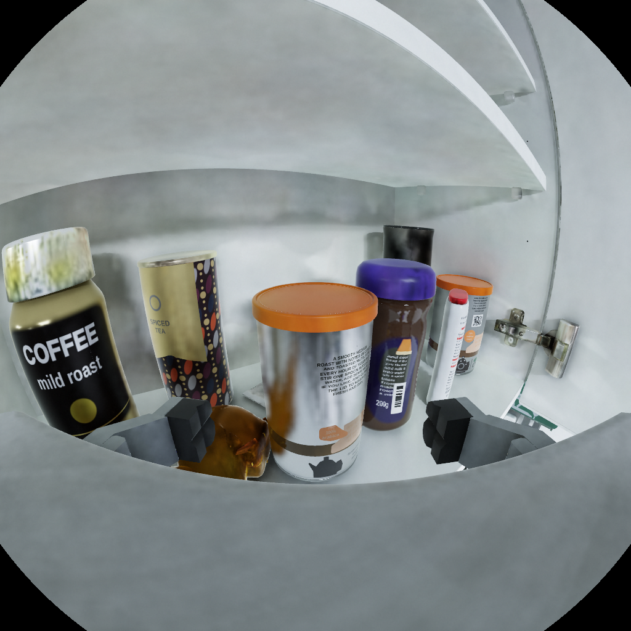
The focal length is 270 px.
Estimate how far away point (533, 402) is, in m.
0.258
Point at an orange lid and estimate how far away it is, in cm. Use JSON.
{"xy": [320, 299], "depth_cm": 15.7}
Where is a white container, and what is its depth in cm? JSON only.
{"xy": [458, 318], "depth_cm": 21.1}
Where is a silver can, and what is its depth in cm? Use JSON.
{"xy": [296, 372], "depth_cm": 14.1}
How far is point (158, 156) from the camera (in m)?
0.166
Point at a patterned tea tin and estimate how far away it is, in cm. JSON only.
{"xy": [179, 324], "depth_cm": 20.2}
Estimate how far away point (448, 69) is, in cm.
6.8
